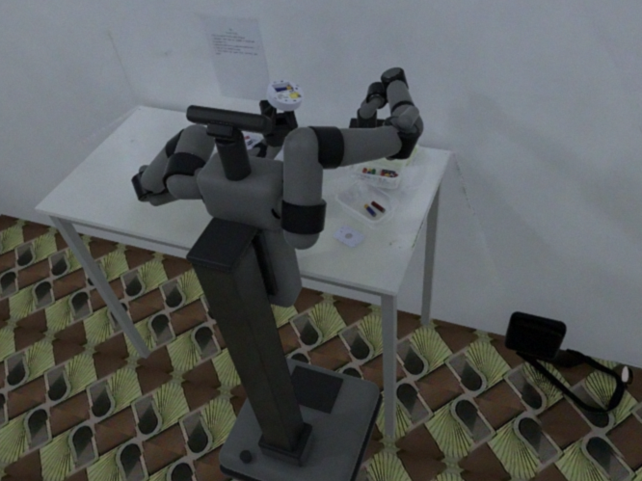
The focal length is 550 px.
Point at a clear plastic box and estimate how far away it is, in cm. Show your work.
Location: (352, 202)
Edge pixels: (344, 188), (391, 218)
Apparent size = √((391 - 344)² + (218 - 188)²) = 56 px
Real size ≈ 16.9 cm
Depth = focal length · real size / apparent size = 550 · 16.9 / 56 = 166.0 cm
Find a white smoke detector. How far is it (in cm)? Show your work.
Location: (280, 97)
Edge pixels: (267, 95), (303, 95)
Apparent size = 303 - 267 = 36 px
Real size ≈ 9.7 cm
Depth = focal length · real size / apparent size = 550 · 9.7 / 36 = 148.2 cm
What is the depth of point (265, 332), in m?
1.385
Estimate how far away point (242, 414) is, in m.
2.038
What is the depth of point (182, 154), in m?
1.245
